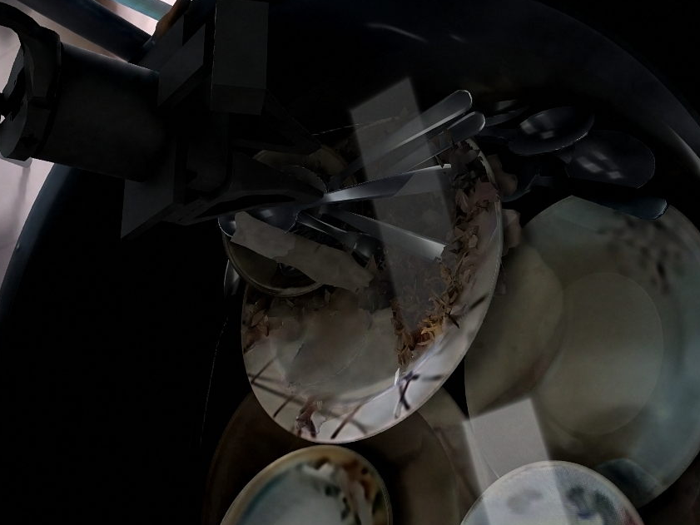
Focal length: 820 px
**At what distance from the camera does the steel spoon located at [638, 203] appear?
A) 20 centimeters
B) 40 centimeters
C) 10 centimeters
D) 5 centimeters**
B)

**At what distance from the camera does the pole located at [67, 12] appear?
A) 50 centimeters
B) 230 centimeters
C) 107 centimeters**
A)

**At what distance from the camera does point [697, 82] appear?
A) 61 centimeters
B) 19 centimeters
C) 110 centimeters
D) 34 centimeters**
D)

